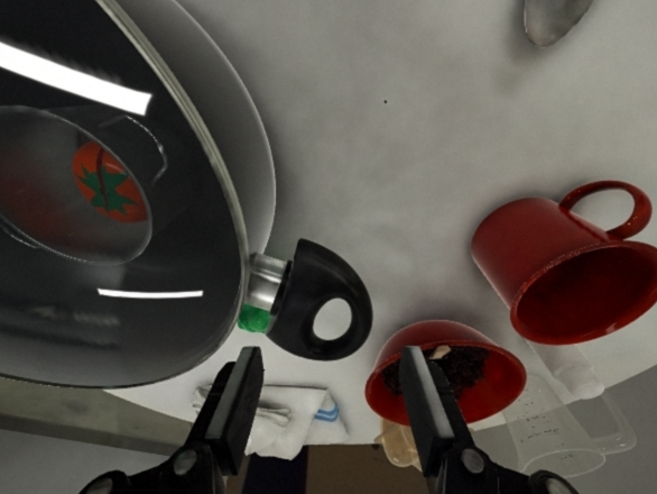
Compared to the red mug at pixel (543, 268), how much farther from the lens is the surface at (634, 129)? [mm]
27 millimeters
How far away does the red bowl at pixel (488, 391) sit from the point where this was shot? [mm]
300 millimeters
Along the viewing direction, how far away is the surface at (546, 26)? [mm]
140 millimeters
